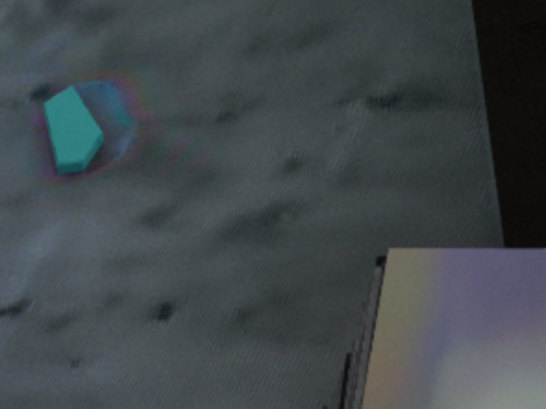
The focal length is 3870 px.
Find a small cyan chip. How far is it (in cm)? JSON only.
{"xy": [73, 115], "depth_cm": 214.5}
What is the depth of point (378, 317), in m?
1.82
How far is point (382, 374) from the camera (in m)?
1.80
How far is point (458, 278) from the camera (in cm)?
183.3
